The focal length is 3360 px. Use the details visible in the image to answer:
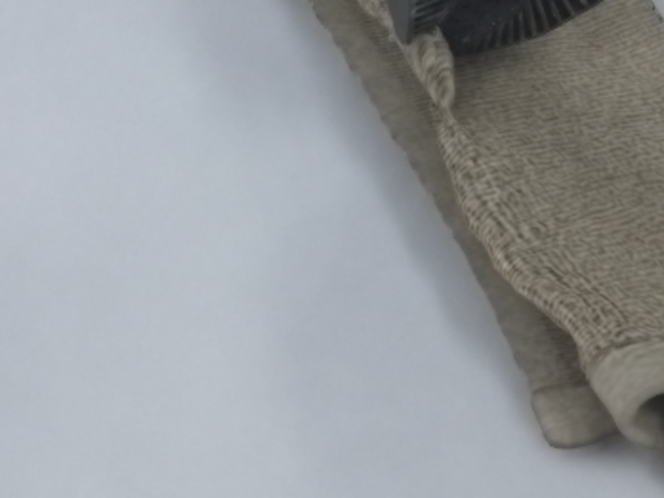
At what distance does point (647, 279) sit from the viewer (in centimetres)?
87.2

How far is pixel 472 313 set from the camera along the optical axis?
89.7cm

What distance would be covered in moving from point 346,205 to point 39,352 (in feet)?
0.317

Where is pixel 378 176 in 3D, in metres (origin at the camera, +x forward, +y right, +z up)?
(0.934, 0.013, 0.020)

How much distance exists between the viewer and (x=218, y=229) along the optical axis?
922 millimetres

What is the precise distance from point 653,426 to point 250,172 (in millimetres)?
150

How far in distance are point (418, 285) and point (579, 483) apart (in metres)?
0.081

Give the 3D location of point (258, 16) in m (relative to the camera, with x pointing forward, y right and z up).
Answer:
(0.982, -0.021, 0.068)

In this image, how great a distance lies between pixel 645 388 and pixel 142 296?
0.146 meters

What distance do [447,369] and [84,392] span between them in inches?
3.75

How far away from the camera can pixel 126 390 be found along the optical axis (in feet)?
2.895

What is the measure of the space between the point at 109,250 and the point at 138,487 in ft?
0.277

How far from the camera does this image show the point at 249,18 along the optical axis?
981 millimetres

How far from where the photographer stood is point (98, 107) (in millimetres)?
957

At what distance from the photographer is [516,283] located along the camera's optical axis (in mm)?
867

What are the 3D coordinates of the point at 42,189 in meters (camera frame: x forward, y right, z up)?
(0.935, -0.080, 0.016)

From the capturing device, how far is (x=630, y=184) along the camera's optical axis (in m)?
0.899

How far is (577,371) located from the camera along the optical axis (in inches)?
34.53
